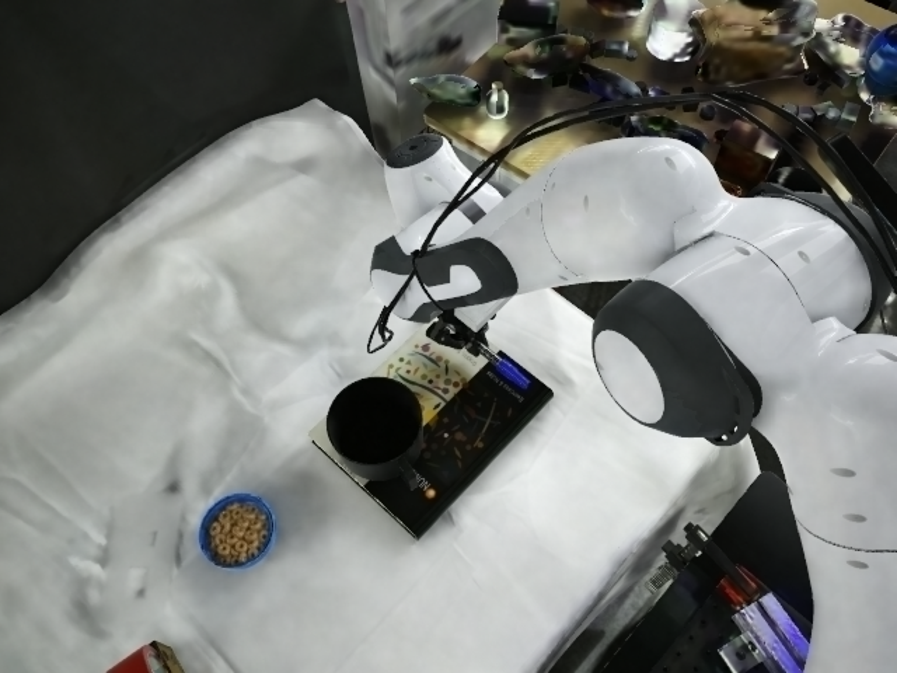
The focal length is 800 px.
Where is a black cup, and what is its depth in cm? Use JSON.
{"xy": [388, 432], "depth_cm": 111.5}
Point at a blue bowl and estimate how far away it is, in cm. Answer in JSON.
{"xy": [252, 530], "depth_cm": 105.0}
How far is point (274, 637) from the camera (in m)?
1.017
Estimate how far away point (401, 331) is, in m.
1.229
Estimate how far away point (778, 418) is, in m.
0.487
